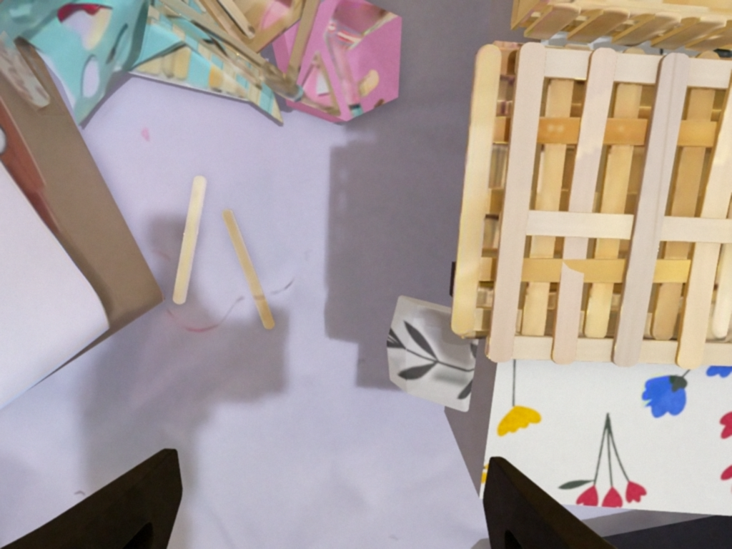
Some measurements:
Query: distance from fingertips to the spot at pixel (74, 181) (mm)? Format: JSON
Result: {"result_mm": 300}
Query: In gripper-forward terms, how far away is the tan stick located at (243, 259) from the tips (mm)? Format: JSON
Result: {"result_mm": 261}
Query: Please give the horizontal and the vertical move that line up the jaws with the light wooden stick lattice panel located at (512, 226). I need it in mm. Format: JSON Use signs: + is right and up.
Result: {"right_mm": 61, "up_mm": 40}
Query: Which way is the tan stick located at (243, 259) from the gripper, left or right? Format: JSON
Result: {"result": "left"}
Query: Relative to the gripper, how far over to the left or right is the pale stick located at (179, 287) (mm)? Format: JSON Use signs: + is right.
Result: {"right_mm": -141}
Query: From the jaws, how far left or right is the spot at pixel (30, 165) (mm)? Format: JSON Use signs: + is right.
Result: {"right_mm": -193}
